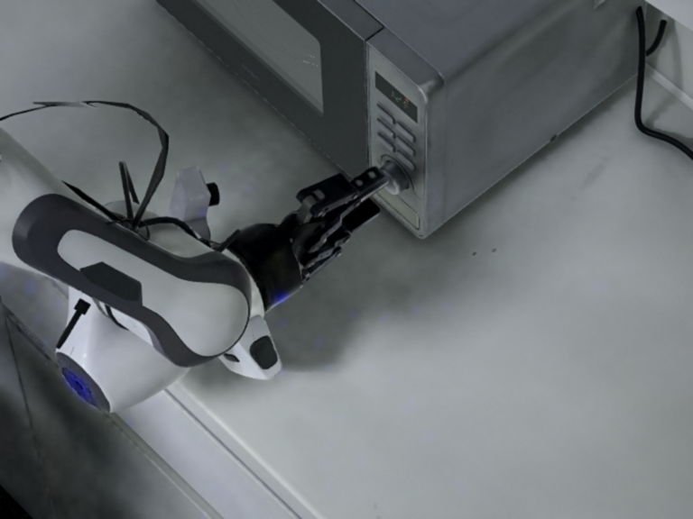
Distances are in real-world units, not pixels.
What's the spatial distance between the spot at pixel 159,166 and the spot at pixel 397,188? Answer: 39 centimetres
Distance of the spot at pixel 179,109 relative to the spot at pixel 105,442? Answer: 39 centimetres
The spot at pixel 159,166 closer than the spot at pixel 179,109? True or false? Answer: true
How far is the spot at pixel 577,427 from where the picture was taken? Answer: 245 centimetres
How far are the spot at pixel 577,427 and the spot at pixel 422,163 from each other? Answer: 28 centimetres
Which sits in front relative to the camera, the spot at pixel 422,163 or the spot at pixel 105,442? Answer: the spot at pixel 422,163
